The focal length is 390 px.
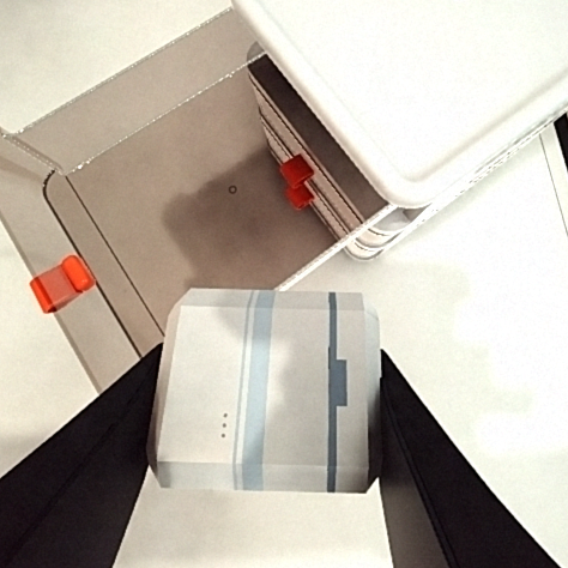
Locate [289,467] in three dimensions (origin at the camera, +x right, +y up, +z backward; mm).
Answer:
(2, -38, -92)

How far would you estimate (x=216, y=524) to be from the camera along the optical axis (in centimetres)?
29.1

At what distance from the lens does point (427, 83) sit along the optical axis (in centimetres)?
14.5

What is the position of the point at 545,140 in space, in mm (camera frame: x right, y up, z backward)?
(213, 117, -287)

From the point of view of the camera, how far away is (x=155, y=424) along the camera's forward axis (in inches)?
3.84

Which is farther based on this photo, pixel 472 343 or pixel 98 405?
pixel 472 343

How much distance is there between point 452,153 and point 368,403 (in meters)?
0.10

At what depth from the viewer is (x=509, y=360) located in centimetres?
28.0

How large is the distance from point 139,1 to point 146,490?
1.281 feet

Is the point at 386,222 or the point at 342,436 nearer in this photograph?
the point at 342,436

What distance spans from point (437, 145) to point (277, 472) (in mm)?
124

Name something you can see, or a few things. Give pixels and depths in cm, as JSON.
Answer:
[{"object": "white earphone case", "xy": [289, 428], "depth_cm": 9.3}, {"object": "small drawer cabinet", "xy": [445, 53], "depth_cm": 14.5}]

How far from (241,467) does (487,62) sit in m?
0.17

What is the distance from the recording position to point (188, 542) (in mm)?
292

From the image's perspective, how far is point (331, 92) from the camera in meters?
0.15

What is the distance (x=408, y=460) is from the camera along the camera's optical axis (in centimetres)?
7.6

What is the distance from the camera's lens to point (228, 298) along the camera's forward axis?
10.4 centimetres
